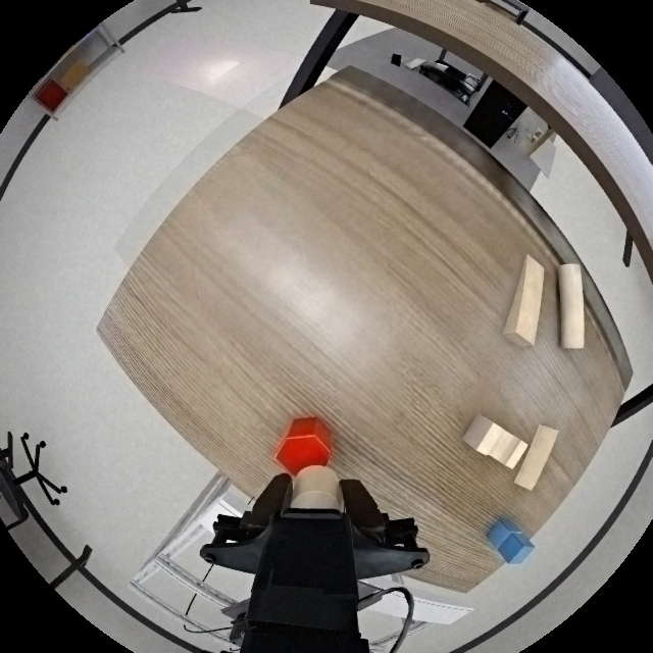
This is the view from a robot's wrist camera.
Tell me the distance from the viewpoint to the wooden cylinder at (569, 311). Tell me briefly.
19.0 centimeters, roughly.
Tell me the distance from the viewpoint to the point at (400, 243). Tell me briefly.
21.4 centimeters, roughly.
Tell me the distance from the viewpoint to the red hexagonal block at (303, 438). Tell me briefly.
17.3 centimeters, roughly.
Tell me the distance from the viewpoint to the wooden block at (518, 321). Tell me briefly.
19.4 centimeters, roughly.
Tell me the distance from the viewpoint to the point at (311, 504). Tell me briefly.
12.1 centimeters, roughly.
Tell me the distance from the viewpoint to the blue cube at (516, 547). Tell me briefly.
15.9 centimeters, roughly.
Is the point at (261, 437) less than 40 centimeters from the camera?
yes
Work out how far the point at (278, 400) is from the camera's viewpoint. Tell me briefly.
Estimated at 21.4 centimeters.
